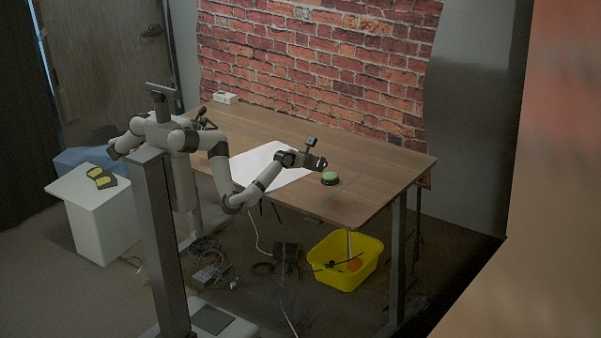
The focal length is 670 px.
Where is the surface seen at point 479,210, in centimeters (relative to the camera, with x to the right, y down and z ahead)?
(110.5, 25.8, 414.7)

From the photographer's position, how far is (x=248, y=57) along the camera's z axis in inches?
150.43

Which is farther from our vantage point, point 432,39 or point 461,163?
point 461,163

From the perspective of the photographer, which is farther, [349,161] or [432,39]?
[349,161]

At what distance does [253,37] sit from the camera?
373.8 cm

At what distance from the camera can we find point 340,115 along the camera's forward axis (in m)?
3.557

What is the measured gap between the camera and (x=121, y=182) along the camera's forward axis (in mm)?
4150

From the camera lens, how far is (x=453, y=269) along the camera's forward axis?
3895 millimetres

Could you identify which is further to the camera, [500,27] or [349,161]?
[500,27]

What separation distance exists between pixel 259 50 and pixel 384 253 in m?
1.424

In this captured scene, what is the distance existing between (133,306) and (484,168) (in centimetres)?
218.0

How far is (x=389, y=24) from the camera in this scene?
3.165 m

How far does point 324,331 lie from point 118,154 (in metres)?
1.398

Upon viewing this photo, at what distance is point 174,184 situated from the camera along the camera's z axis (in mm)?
2770

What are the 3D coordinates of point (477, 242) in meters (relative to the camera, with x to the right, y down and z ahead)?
(1.085, 0.452, 4.116)

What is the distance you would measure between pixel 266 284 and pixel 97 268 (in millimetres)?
1060

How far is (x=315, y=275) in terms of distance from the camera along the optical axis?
12.708 feet
